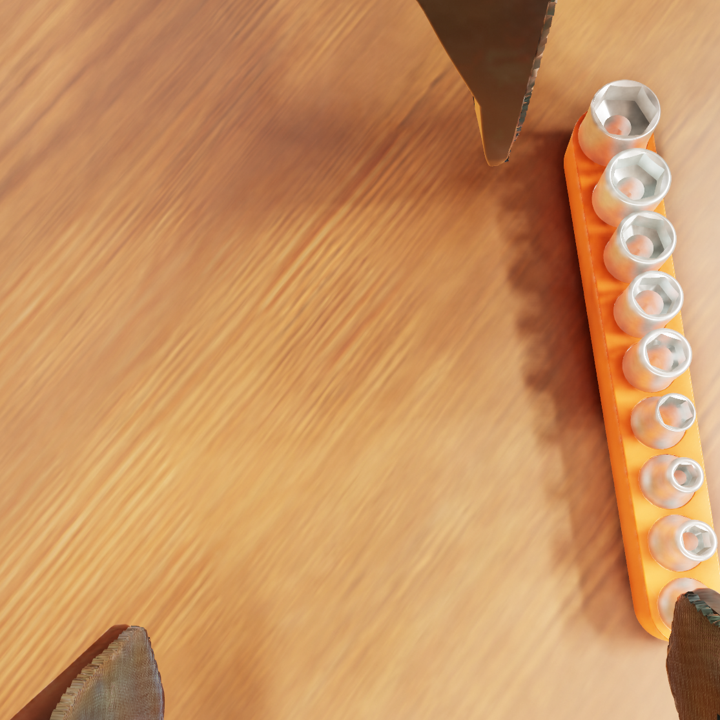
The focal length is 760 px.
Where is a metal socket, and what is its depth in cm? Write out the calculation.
Pixel: (606, 124)
Edge pixels: (589, 108), (649, 138)
Apparent span = sqrt((649 - 589)^2 + (138 - 108)^2) = 67 px
Physical span ≈ 1.5 cm
Depth = focal length * physical span / apparent span = 760 * 1.5 / 67 = 17.0 cm
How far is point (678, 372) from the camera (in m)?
0.154
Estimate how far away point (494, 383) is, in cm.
18.0
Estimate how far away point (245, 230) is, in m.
0.193
